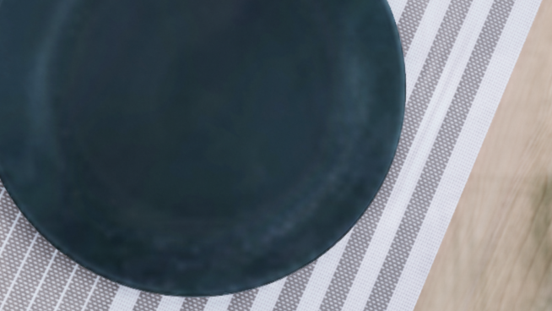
What's the distance to the spot at pixel (416, 231) from the camera position? 0.375 meters
What's the distance to the round plate at (285, 113) from the camera position? 0.369 meters
What's the distance to the spot at pixel (489, 30) from the camera position? 0.384 meters
What's the distance to the spot at pixel (256, 243) from the camera position? 0.357 meters
What's the distance to the spot at pixel (6, 138) from the camera position? 0.346 meters
What's the distance to the spot at pixel (209, 126) from the camera position? 0.368 meters
In three-dimensional space, how far apart are the spot at pixel (509, 151) and the round plate at (285, 113)? 0.128 meters
